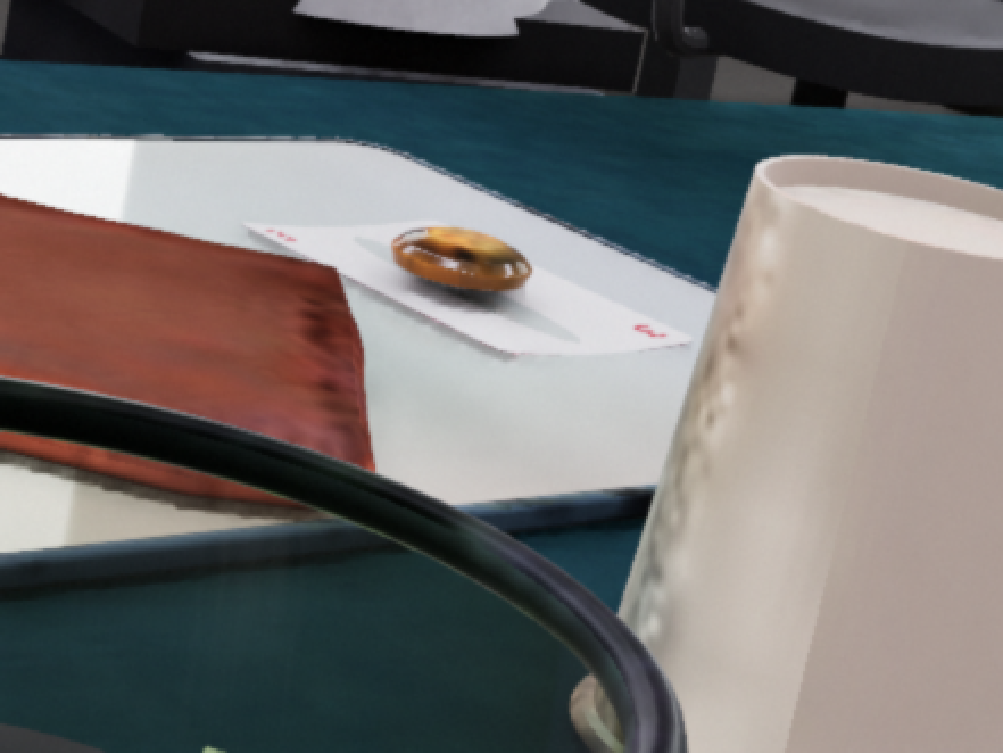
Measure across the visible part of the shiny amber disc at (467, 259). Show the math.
Real size ≈ 3.0 cm
Edge pixels: (391, 244), (531, 272)
Apparent size = √((531 − 391)² + (272 − 244)²) = 143 px
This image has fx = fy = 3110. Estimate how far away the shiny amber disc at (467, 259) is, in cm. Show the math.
Distance from the camera = focal length × real size ÷ apparent size = 3110 × 3.0 ÷ 143 = 65.2 cm
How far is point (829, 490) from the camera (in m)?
0.417
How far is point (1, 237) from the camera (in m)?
0.568
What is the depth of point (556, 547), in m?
0.529
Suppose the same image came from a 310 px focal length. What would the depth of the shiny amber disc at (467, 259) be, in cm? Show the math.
Distance from the camera = focal length × real size ÷ apparent size = 310 × 3.0 ÷ 143 = 6.5 cm
